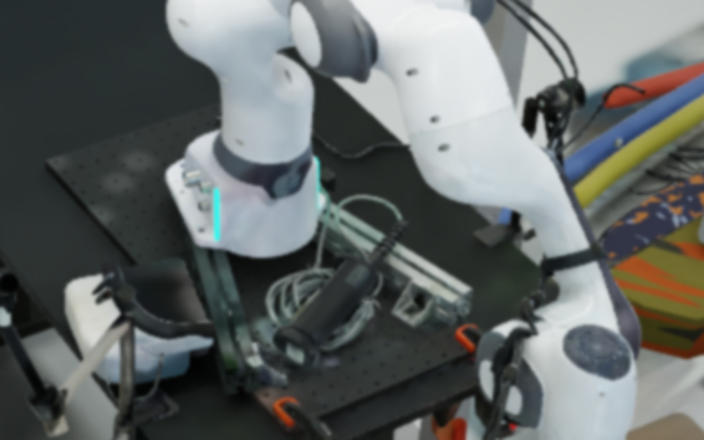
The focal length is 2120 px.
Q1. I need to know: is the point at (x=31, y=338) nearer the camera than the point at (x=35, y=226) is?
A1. no

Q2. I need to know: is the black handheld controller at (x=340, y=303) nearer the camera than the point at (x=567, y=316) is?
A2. no

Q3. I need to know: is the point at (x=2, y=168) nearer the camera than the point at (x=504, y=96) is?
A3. no

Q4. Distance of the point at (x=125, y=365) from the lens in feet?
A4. I'd estimate 7.9 feet.

